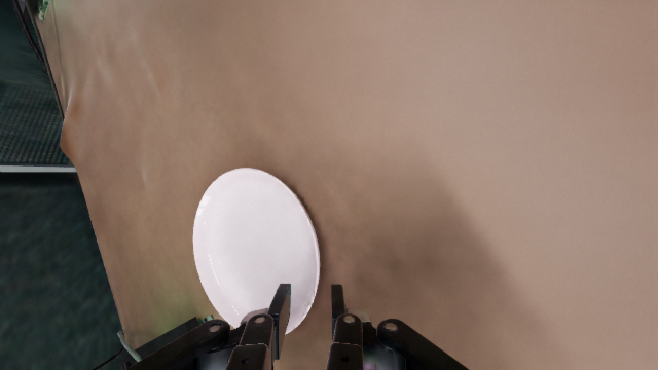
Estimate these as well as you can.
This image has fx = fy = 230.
From the camera's viewpoint, is point [182, 119] closer in than point [557, 280]? Write 1 for yes and 0 for no.
Answer: 0
How far off is point [557, 280] from point [182, 119]? Reply in plain English.
Answer: Roughly 433 mm in a straight line.
Need the farther of point [359, 119] and point [557, 117] from the camera. Reply in plain English.
Answer: The more distant is point [359, 119].
